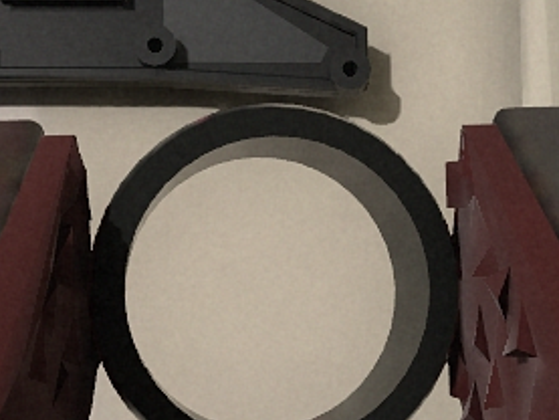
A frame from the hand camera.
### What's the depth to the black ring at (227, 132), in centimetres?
6.8

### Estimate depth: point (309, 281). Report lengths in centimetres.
14.5

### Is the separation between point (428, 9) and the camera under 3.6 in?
No

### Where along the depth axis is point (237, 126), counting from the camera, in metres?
0.068

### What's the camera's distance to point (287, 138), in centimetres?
6.8

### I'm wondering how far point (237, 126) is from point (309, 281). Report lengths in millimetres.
79

